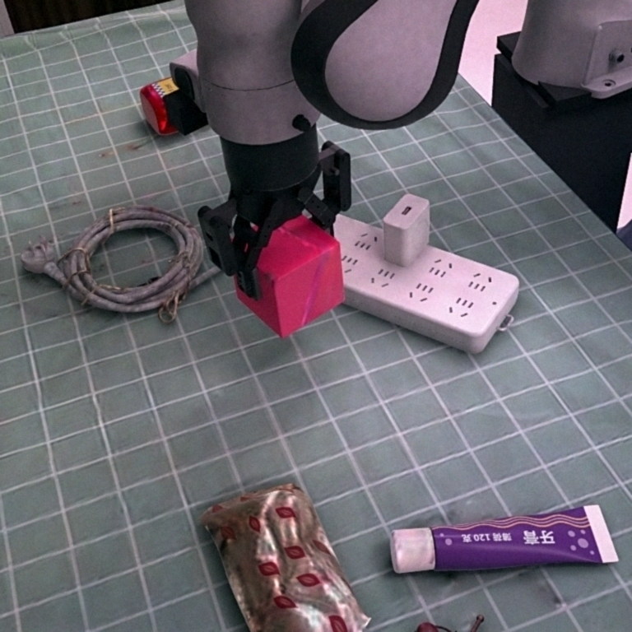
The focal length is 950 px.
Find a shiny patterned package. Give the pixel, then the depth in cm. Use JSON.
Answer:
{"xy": [253, 534], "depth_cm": 73.3}

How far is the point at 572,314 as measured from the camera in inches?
36.09

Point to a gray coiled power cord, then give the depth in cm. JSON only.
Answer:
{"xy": [39, 261], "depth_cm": 100.7}

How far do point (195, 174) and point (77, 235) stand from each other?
0.159 m

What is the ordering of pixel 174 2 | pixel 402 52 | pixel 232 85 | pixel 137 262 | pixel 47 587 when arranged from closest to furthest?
1. pixel 402 52
2. pixel 232 85
3. pixel 47 587
4. pixel 137 262
5. pixel 174 2

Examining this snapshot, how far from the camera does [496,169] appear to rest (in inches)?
42.88

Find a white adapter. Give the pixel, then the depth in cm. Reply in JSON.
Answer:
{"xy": [411, 224], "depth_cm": 91.1}

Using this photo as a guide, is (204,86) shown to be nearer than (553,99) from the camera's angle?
Yes

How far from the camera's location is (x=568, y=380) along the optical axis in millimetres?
863

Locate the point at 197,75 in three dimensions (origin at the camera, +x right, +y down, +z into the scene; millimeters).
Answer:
(-86, -176, 698)

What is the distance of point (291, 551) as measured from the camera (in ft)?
2.377

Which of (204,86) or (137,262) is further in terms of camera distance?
(137,262)

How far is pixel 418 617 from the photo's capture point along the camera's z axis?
0.712m

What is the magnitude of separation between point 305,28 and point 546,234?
1.707ft

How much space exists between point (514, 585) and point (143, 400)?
37.2 cm

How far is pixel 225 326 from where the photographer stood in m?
0.944

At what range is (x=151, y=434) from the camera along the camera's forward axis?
853mm

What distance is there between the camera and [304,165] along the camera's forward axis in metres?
0.726

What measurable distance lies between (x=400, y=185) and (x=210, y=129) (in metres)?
0.266

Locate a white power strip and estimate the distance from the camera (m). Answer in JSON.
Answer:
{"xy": [437, 285], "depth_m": 0.919}

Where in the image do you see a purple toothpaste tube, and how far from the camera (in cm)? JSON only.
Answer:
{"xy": [570, 534], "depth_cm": 73.6}

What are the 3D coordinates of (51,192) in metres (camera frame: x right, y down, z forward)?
(-0.311, -0.145, 1.121)
